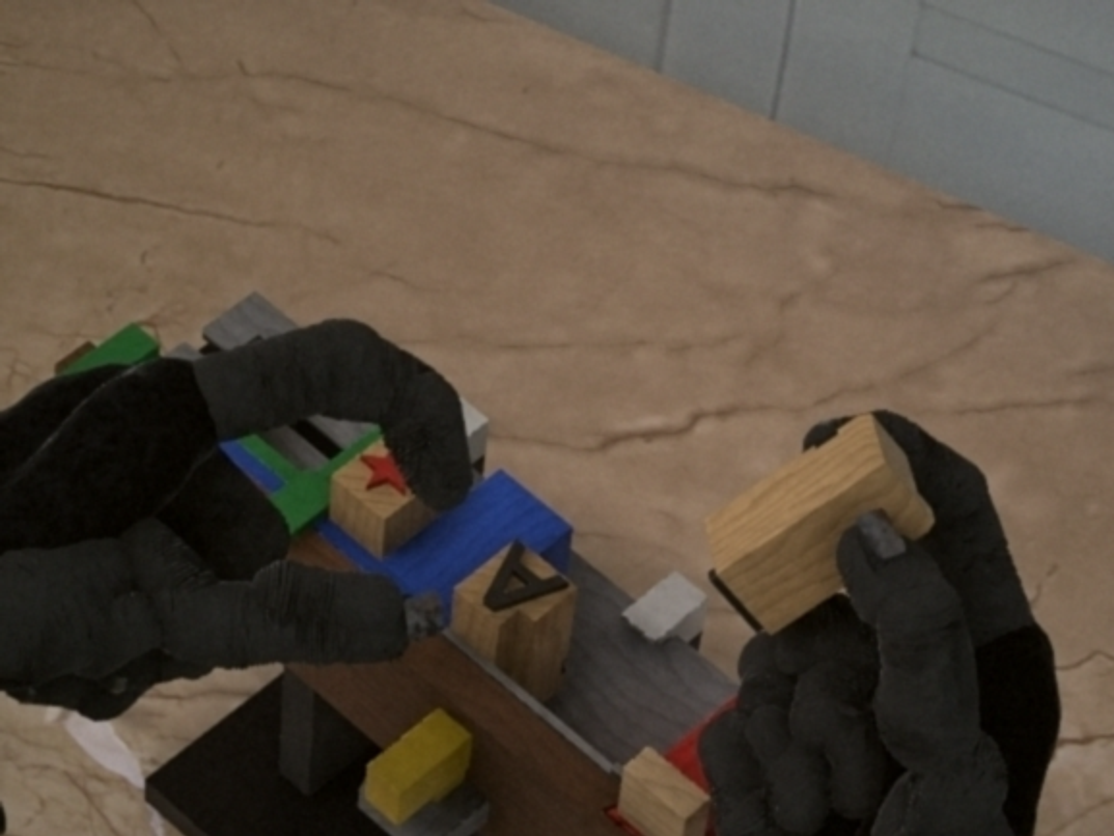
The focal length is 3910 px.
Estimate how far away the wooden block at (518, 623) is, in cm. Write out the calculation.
True span ≈ 3.3 cm
Edges: (488, 659), (561, 573)
Span in the image = √((561 - 488)² + (659 - 573)²) = 113 px
Distance = focal length · true span / span in the image = 3910 · 3.3 / 113 = 114.2 cm
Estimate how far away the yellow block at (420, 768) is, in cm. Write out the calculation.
True span ≈ 3.4 cm
Edges: (374, 806), (467, 730)
Span in the image = √((467 - 374)² + (806 - 730)²) = 120 px
Distance = focal length · true span / span in the image = 3910 · 3.4 / 120 = 110.8 cm
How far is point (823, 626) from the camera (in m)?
0.993
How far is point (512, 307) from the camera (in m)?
1.427
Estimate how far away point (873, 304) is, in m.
1.444
